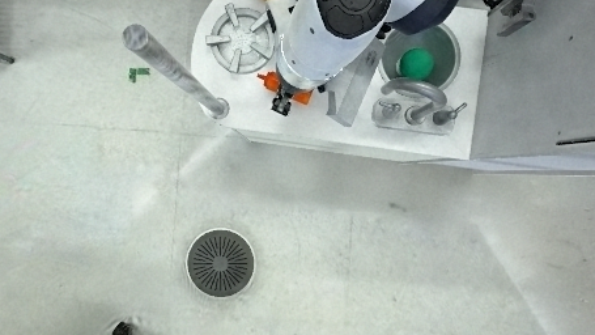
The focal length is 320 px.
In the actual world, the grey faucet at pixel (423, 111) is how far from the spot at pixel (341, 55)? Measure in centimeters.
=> 31.4
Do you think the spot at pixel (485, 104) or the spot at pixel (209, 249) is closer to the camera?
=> spot at pixel (485, 104)
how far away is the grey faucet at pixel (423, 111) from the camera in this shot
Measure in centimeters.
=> 58.4
